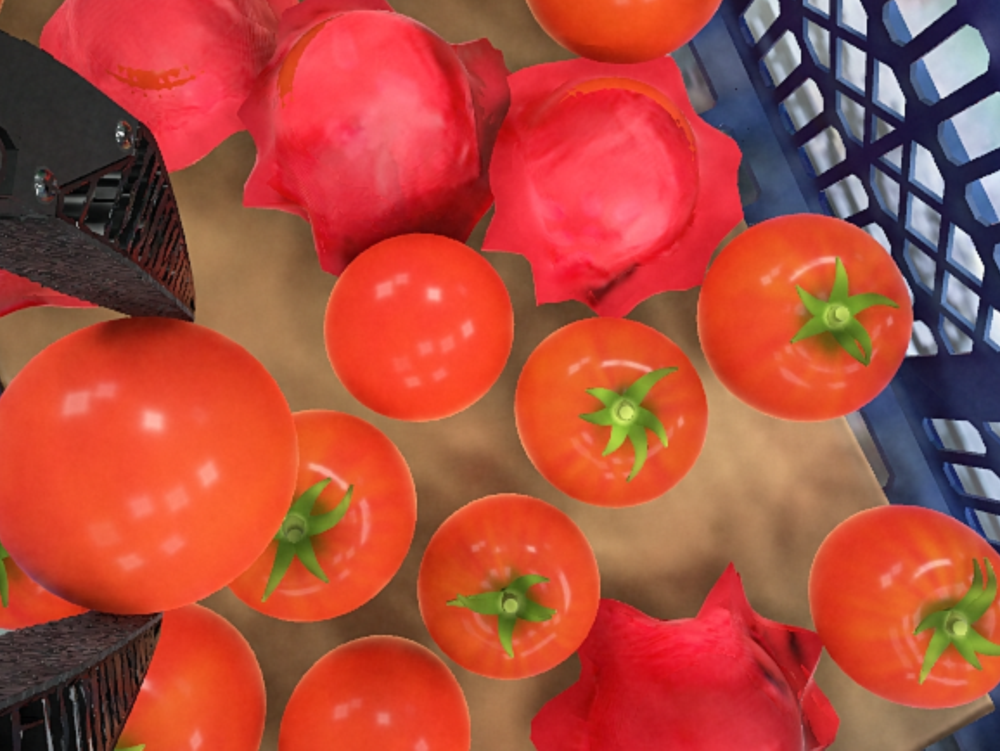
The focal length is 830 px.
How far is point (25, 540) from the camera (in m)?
0.153
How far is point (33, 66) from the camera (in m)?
0.120
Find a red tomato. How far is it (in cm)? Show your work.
Location: (154, 462)
Edges: (140, 317), (140, 614)
Apparent size = 614 − 317 = 297 px
True size ≈ 5.8 cm
Distance from the camera = focal length × true size / apparent size = 830 × 5.8 / 297 = 16.2 cm
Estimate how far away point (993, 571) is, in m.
0.236
